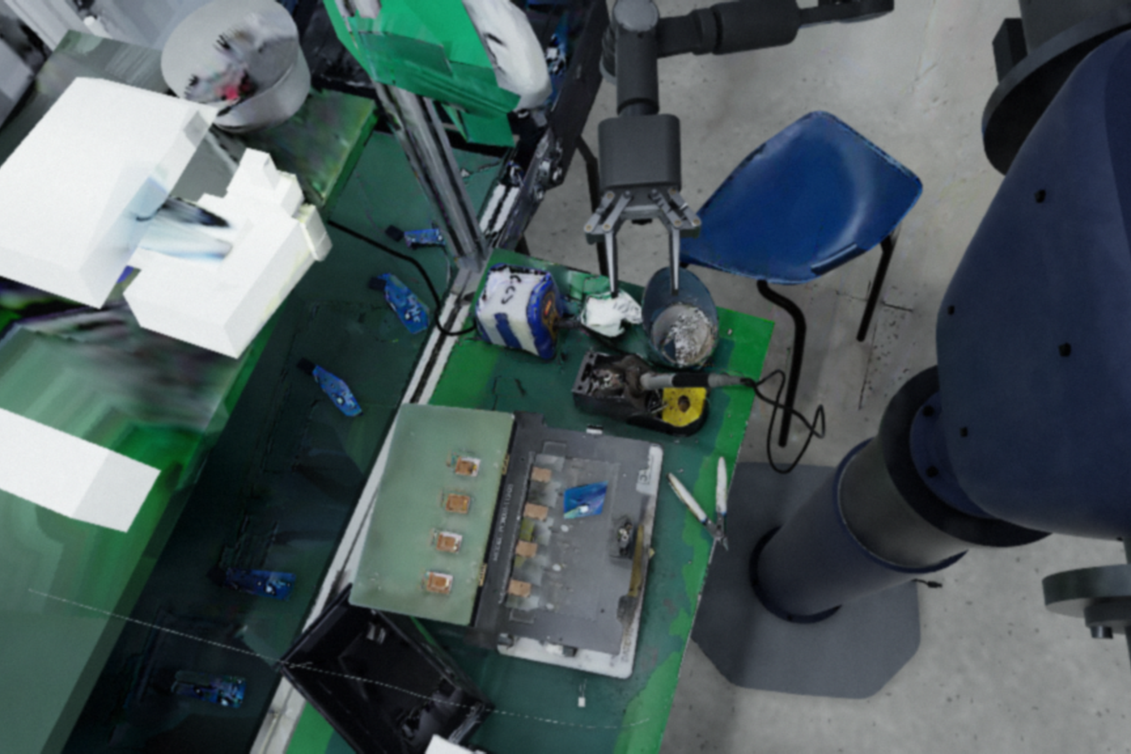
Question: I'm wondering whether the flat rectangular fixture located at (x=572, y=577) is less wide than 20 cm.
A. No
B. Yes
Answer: A

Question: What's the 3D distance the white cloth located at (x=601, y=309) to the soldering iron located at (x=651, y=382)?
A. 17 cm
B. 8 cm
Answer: A

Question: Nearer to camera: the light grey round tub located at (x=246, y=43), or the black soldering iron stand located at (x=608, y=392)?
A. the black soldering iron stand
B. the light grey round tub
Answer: B

